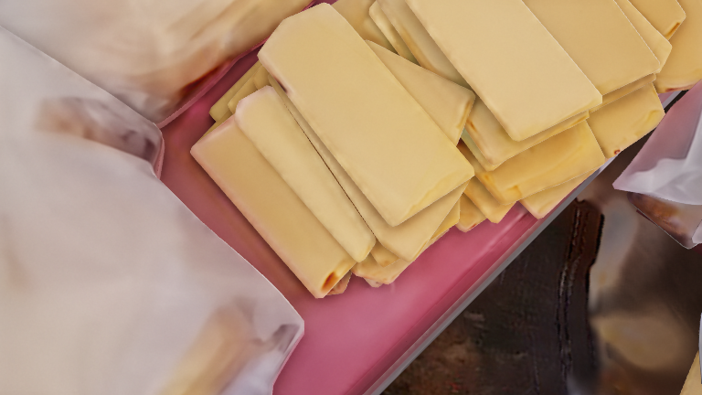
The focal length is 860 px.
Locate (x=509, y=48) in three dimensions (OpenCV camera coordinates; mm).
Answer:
(185, -173, 1004)

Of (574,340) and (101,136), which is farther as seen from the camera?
(574,340)

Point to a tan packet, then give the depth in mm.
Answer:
(505,43), 1006 mm

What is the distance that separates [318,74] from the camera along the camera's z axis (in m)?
1.037

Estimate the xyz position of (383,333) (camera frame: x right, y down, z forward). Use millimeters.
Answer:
(39, 161, 1024)

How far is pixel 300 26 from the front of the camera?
106.1cm

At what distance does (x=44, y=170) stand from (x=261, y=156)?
0.830 ft

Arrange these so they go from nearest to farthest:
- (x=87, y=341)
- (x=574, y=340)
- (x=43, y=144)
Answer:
(x=87, y=341), (x=43, y=144), (x=574, y=340)

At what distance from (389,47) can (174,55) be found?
270 millimetres

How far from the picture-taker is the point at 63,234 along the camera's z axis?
0.945 metres

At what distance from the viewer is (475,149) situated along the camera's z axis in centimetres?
101.8

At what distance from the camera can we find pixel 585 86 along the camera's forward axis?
98.7 cm

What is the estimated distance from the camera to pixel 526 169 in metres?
1.016

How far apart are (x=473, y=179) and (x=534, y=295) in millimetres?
667

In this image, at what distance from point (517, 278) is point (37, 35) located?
99.1 cm

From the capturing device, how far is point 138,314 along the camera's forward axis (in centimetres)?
91.5

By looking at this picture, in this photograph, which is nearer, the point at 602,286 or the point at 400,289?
the point at 400,289

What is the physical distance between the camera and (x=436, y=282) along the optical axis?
1039mm
